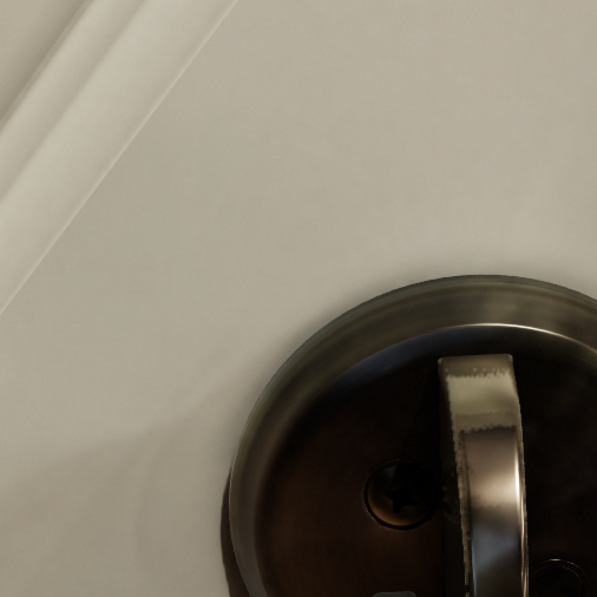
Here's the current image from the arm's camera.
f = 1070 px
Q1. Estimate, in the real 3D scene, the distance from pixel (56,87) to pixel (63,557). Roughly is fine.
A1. 6 cm

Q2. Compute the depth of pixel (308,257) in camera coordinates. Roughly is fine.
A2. 13 cm

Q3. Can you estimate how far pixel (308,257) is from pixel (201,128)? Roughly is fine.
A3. 2 cm

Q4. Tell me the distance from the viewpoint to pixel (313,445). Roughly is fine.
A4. 13 cm

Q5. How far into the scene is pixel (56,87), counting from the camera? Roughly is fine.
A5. 14 cm

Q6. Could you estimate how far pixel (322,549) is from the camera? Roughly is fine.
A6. 13 cm

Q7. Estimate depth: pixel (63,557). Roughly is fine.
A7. 14 cm

